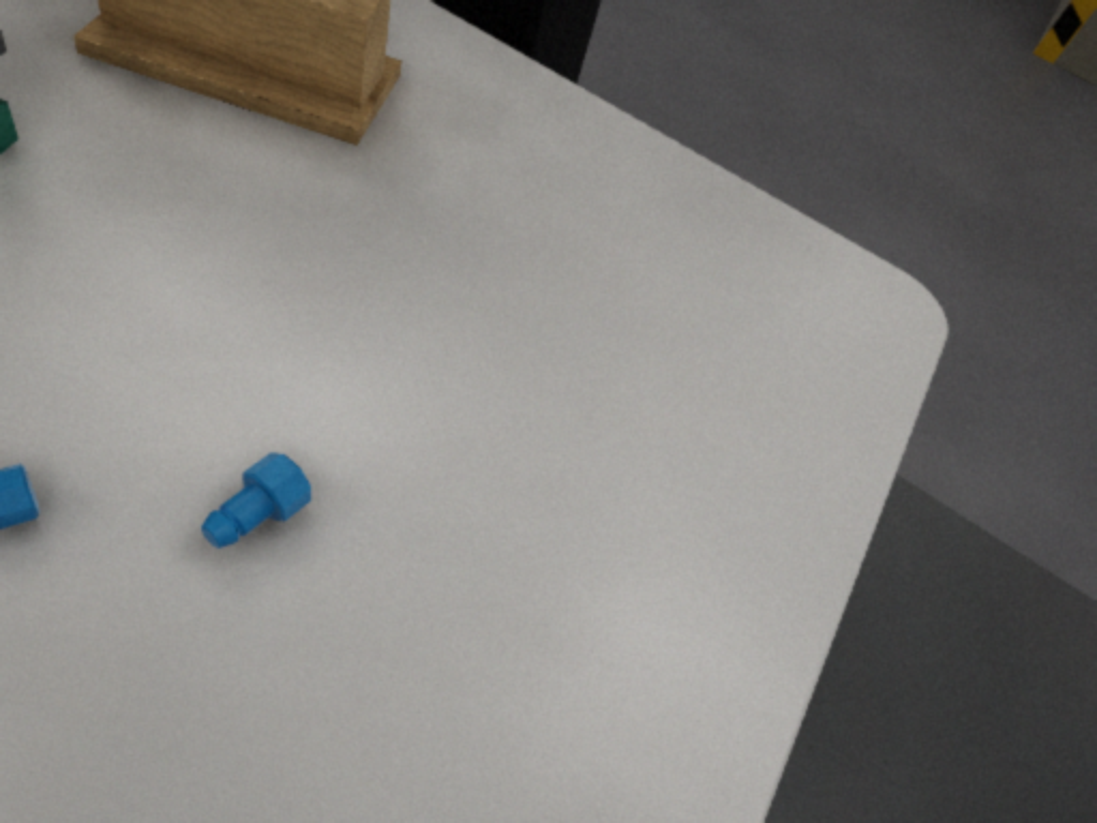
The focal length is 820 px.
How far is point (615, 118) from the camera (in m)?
0.51
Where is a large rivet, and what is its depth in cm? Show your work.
Position in the image: (286, 491)
Endpoints: (206, 537), (301, 469)
Span in pixels = √((301 - 206)² + (537 - 469)²) = 117 px
True span ≈ 3.8 cm
Distance = focal length × true span / span in pixels = 820 × 3.8 / 117 = 26.6 cm
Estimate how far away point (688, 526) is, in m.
0.34
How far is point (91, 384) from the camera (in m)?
0.31
